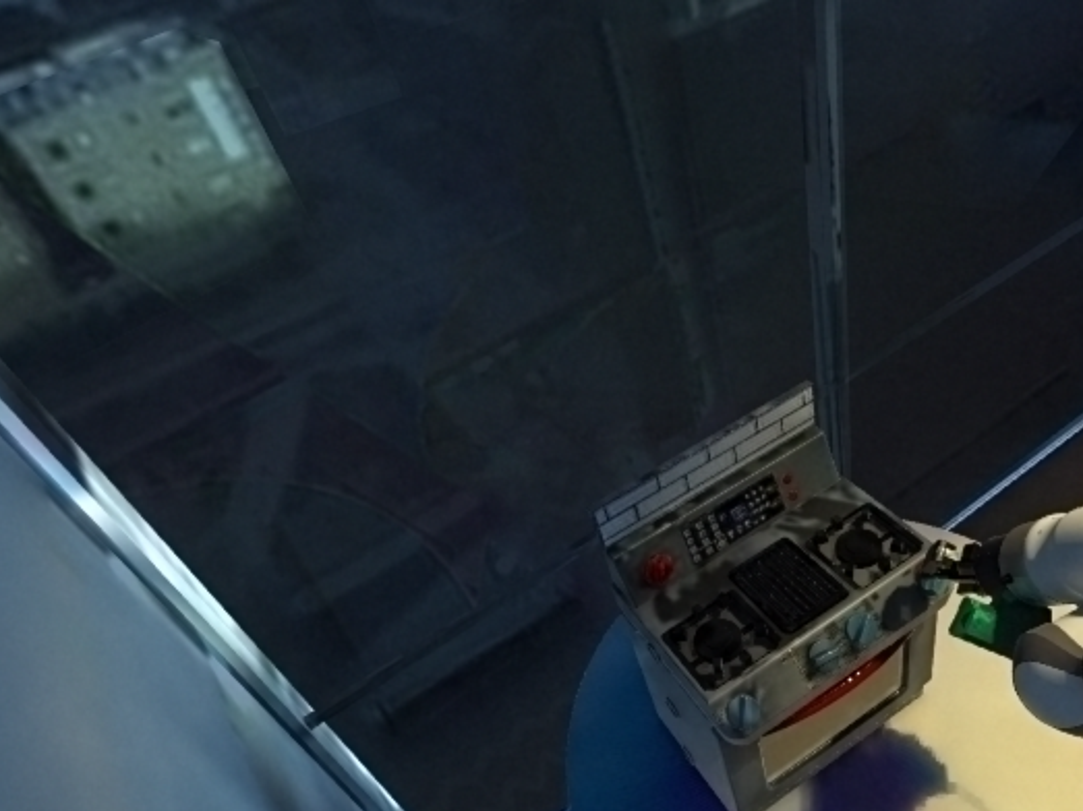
(1) With the gripper opened to 700 millimetres, will the grey toy oven fit between the fingers?
Solution: yes
